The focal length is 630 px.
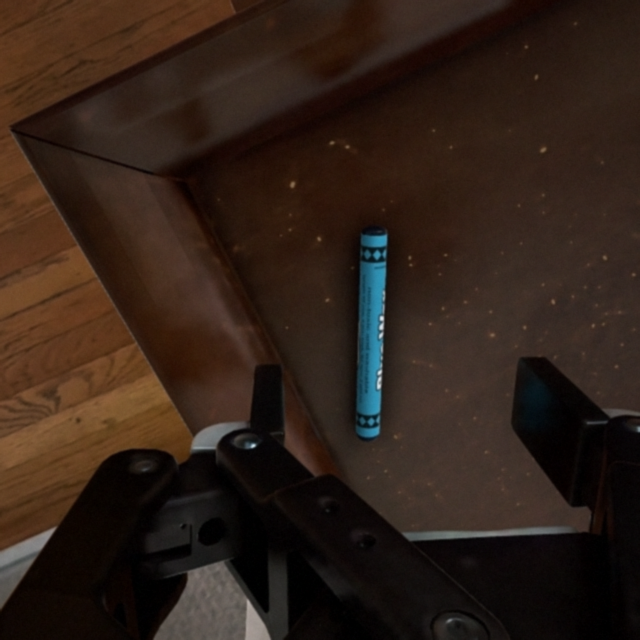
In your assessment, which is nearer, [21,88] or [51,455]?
[21,88]

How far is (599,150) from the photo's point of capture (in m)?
0.20

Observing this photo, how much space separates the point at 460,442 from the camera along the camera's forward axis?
0.775 ft

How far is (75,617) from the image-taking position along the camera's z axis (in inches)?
3.10

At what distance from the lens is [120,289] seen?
0.18 m

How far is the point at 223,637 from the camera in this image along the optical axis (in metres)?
1.08

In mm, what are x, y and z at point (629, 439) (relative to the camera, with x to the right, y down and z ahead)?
(58, 23, 119)

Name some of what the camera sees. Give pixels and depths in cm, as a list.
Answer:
- blue cylinder [365,421]: 22.1 cm

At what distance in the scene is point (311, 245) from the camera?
20.8 cm

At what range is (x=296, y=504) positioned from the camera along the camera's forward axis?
93 millimetres

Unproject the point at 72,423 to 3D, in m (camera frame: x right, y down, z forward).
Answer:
(-0.368, 0.154, 0.941)

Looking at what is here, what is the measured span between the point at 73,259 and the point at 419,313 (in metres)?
0.75

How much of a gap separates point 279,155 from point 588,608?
15.3 cm

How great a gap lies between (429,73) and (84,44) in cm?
71.8

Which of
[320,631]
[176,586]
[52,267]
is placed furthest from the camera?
[52,267]

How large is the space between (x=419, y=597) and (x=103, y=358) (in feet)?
2.94

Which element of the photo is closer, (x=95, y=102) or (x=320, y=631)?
(x=320, y=631)

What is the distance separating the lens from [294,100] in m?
0.18
